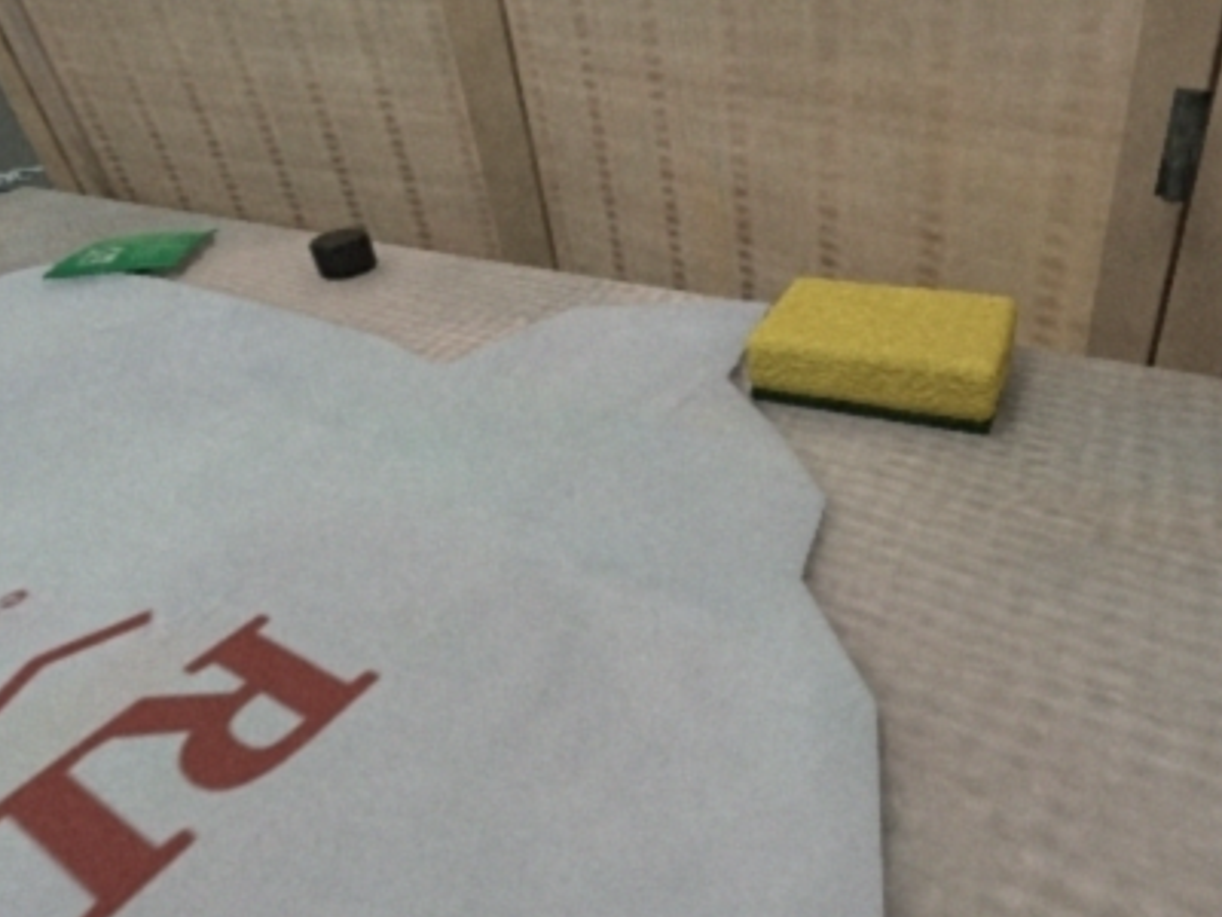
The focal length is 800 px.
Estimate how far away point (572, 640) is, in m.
0.225
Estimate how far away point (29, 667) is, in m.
0.234
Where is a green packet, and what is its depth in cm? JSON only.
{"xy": [135, 252], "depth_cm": 54.0}
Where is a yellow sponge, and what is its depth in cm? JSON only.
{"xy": [957, 349], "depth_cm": 29.8}
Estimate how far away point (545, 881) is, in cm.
16.9
